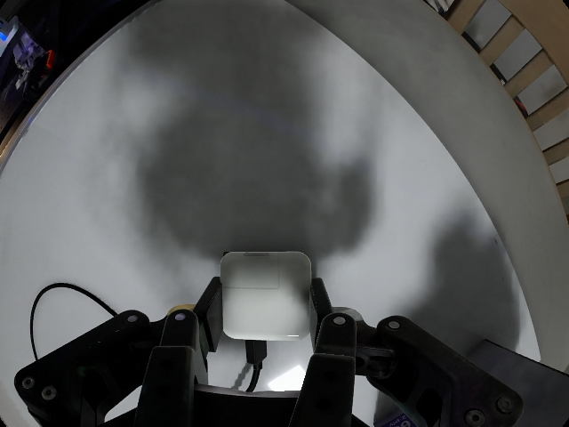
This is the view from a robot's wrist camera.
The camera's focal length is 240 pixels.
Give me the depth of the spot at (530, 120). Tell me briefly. Close to 20.5 cm.
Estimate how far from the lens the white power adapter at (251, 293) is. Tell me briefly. Its depth is about 10.9 cm.
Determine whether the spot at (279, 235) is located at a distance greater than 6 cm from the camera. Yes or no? yes
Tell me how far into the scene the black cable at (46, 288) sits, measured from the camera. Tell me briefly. Somewhere near 13.3 cm.
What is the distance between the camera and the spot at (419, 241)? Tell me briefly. Its depth is about 14.1 cm.
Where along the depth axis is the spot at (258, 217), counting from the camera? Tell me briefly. Maybe 14.3 cm.
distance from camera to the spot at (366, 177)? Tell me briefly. 14.5 cm from the camera.
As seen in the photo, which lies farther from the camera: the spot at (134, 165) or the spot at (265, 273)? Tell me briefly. The spot at (134, 165) lies farther out.
